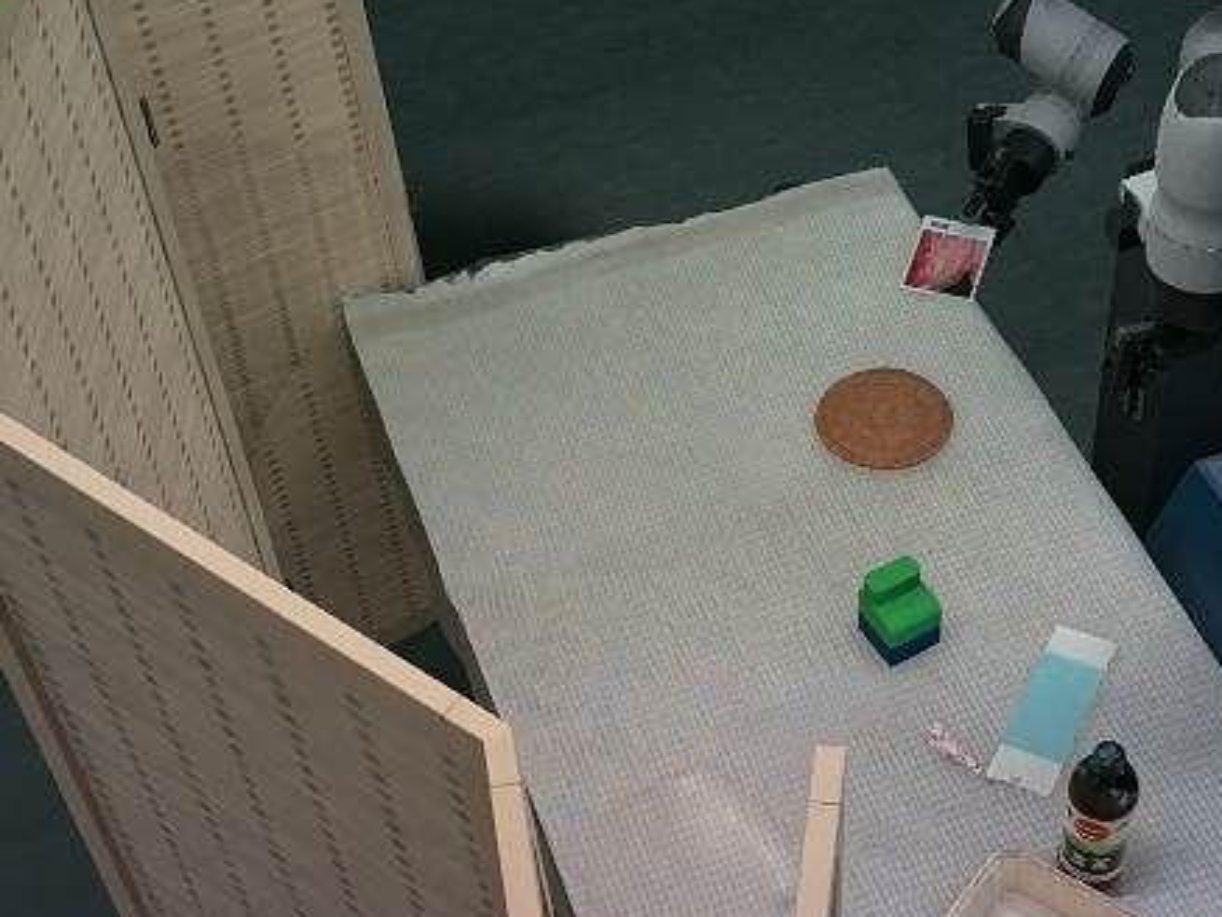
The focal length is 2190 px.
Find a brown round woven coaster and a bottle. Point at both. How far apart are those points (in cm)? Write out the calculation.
Brown round woven coaster: at (868, 417), depth ~ 253.2 cm
Bottle: at (1083, 834), depth ~ 204.0 cm
Gap across the image ~ 44.0 cm
Depth gap = 253.2 - 204.0 = 49.2 cm
Total distance = sqrt(gap across the image**2 + depth gap**2) = sqrt(44.0**2 + 49.2**2) = 66.0 cm
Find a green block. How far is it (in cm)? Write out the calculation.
Position in the image: (904, 605)
Opposite edges: (879, 567), (914, 636)
Size in pixels = sqrt((914 - 879)**2 + (636 - 567)**2) = 77 px
Real size ~ 8.1 cm
Distance = focal length * real size / size in pixels = 2190 * 8.1 / 77 = 230.4 cm
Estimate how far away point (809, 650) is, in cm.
232.2
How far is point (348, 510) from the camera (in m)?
2.978
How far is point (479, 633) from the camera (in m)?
2.358
